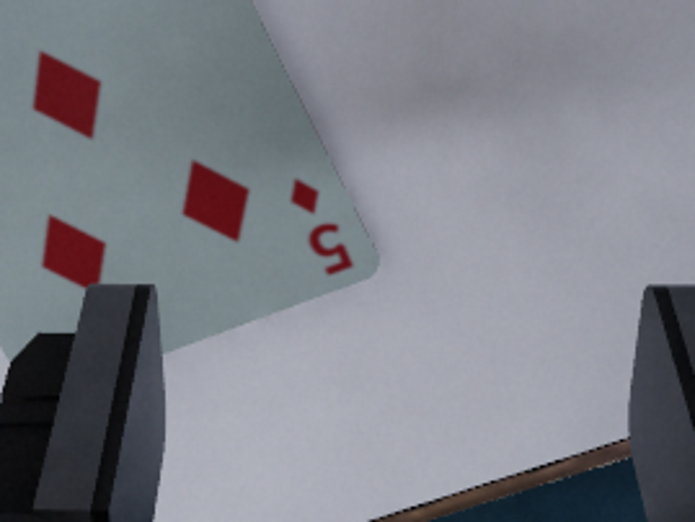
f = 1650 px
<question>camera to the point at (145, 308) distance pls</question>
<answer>Around 6.5 in.</answer>
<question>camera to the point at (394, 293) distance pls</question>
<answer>Around 9.2 in.</answer>
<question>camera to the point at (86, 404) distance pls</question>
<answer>Around 6.0 in.</answer>
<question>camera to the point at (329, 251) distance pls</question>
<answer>Around 9.0 in.</answer>
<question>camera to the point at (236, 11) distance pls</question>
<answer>Around 8.3 in.</answer>
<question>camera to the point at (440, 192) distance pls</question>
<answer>Around 8.9 in.</answer>
